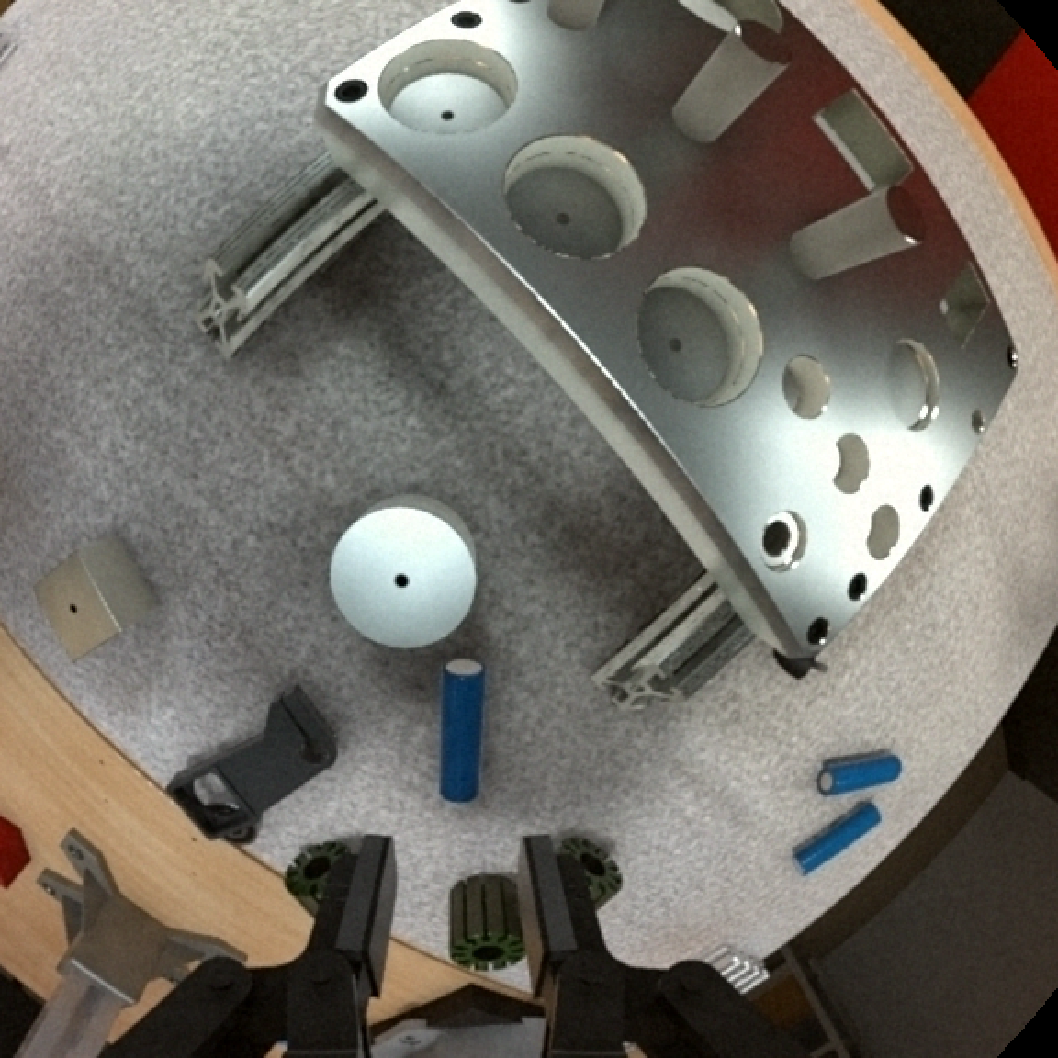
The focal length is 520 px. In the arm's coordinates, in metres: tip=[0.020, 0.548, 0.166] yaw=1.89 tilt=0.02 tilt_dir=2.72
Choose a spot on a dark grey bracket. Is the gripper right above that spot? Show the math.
Dark grey bracket: pixel (298, 720)
Where the gripper would land: (456, 706)
Gap right in the picture ≈ -0.067 m
Gap up in the picture ≈ -0.014 m
Picture right, in the arm's axes = (cos(yaw), sin(yaw)) = (cos(1.89), sin(1.89)) = (-0.314, 0.949)
Picture up, in the arm's axes = (-sin(yaw), cos(yaw)) = (-0.949, -0.314)
Move = gap right * picture right + gap up * picture up = -0.067 * (-0.314, 0.949) + (-0.014) * (-0.949, -0.314) = (0.034, -0.059) m
Goal = tip + move = (0.020, 0.548) + (0.034, -0.059) = (0.054, 0.489) m
Distance to move = sqrt(0.034^2 + (-0.059)^2) = 0.068 m
Lined up (within 0.02 m)? 0.068 >= 0.02, so no
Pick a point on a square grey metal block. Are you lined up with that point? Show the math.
Square grey metal block: pixel (72, 607)
Where the gripper would land: (456, 706)
Gap right in the picture ≈ -0.159 m
Gap up in the picture ≈ 0.040 m
Picture right, in the arm's axes = (cos(yaw), sin(yaw)) = (cos(1.89), sin(1.89)) = (-0.314, 0.949)
Picture up, in the arm's axes = (-sin(yaw), cos(yaw)) = (-0.949, -0.314)
Move = gap right * picture right + gap up * picture up = -0.159 * (-0.314, 0.949) + 0.040 * (-0.949, -0.314) = (0.012, -0.163) m
Goal = tip + move = (0.020, 0.548) + (0.012, -0.163) = (0.032, 0.385) m
Distance to move = sqrt(0.012^2 + (-0.163)^2) = 0.163 m
Lined up (within 0.02 m)? 0.163 >= 0.02, so no
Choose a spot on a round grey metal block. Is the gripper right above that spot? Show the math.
Round grey metal block: pixel (393, 555)
Where the gripper would land: (456, 706)
Gap right in the picture ≈ -0.020 m
Gap up in the picture ≈ 0.064 m
Picture right, in the arm's axes = (cos(yaw), sin(yaw)) = (cos(1.89), sin(1.89)) = (-0.314, 0.949)
Picture up, in the arm's axes = (-sin(yaw), cos(yaw)) = (-0.949, -0.314)
Move = gap right * picture right + gap up * picture up = -0.020 * (-0.314, 0.949) + 0.064 * (-0.949, -0.314) = (-0.054, -0.039) m
Goal = tip + move = (0.020, 0.548) + (-0.054, -0.039) = (-0.034, 0.509) m
Distance to move = sqrt((-0.054)^2 + (-0.039)^2) = 0.067 m
Lined up (within 0.02 m)? 0.067 >= 0.02, so no
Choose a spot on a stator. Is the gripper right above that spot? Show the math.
Stator: pixel (487, 932)
Where the gripper would land: (456, 706)
Gap right in the picture ≈ 0.015 m
Gap up in the picture ≈ -0.127 m
Picture right, in the arm's axes = (cos(yaw), sin(yaw)) = (cos(1.89), sin(1.89)) = (-0.314, 0.949)
Picture up, in the arm's axes = (-sin(yaw), cos(yaw)) = (-0.949, -0.314)
Move = gap right * picture right + gap up * picture up = 0.015 * (-0.314, 0.949) + (-0.127) * (-0.949, -0.314) = (0.116, 0.054) m
Goal = tip + move = (0.020, 0.548) + (0.116, 0.054) = (0.136, 0.602) m
Distance to move = sqrt(0.116^2 + 0.054^2) = 0.128 m
Lined up (within 0.02 m)? 0.128 >= 0.02, so no
